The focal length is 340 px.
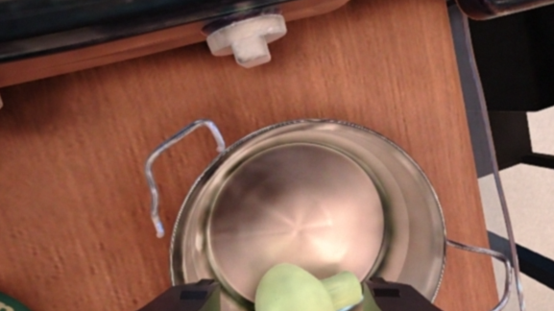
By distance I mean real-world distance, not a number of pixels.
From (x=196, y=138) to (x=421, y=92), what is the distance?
0.331 feet

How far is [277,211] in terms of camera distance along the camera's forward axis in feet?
0.483

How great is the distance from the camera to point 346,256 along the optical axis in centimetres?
15.4

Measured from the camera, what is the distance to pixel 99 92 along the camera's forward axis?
0.132m

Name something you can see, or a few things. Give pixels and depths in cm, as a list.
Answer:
- green toy vegetable (293, 300): 12.3 cm

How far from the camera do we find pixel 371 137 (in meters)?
0.119

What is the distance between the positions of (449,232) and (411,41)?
0.093m

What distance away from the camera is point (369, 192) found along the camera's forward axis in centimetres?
15.2

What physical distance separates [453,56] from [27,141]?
177 mm

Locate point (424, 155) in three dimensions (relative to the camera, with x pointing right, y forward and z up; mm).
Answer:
(69, 156, 0)

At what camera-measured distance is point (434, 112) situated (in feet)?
0.505

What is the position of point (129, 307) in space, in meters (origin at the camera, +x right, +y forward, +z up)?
(-0.059, 0.145, -0.061)

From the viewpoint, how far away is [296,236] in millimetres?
150

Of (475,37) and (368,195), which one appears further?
(475,37)

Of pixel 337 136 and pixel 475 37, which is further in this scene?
pixel 475 37

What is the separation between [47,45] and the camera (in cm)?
9.5

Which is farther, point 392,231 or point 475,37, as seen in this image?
point 475,37

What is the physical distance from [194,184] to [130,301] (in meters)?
0.069
